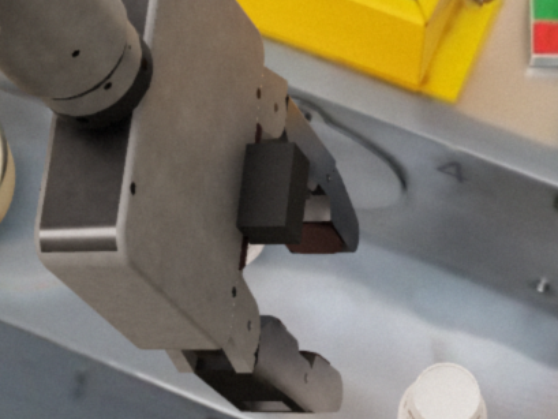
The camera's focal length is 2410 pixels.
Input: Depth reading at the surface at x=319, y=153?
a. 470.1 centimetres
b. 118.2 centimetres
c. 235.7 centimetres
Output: b
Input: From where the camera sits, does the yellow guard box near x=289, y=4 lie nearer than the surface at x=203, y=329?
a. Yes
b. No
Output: b
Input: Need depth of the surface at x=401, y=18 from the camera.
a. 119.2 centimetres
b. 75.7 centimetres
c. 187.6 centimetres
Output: a
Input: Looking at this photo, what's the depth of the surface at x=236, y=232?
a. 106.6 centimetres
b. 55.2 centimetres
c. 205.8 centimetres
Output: a
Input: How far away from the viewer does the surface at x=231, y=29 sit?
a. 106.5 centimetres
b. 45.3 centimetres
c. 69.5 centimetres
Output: a
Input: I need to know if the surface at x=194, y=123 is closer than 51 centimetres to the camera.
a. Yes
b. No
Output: b
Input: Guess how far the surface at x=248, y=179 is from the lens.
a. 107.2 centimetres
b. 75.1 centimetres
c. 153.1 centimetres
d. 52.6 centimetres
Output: a
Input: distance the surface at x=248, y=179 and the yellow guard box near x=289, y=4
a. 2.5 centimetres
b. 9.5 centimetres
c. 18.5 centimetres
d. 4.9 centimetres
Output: c
